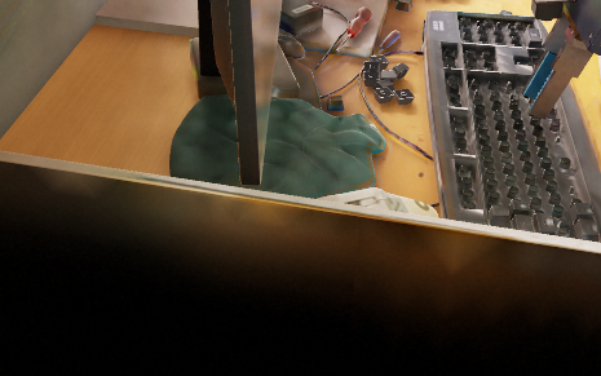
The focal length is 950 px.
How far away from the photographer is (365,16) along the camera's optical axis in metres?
1.114

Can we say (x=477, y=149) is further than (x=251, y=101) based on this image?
Yes

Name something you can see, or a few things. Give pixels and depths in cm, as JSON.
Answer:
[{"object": "black monitor", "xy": [247, 5], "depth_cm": 65.8}]

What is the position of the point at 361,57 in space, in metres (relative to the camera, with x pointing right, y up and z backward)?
(0.070, 0.149, -1.087)

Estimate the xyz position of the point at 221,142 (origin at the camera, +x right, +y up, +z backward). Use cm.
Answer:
(-7.3, 4.2, -88.9)

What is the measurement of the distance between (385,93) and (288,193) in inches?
8.61

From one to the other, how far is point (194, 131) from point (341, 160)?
143 millimetres

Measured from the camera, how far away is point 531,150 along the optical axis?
0.931 meters

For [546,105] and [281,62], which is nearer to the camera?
[546,105]

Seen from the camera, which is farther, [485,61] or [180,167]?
[485,61]

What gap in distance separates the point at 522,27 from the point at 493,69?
0.122 m

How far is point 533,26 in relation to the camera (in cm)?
114.9

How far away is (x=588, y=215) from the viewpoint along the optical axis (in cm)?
82.2

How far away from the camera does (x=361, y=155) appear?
0.912 m

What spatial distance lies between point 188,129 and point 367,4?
363 millimetres

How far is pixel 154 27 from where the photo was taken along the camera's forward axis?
110.9cm

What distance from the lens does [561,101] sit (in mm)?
990

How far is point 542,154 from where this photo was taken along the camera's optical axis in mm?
919
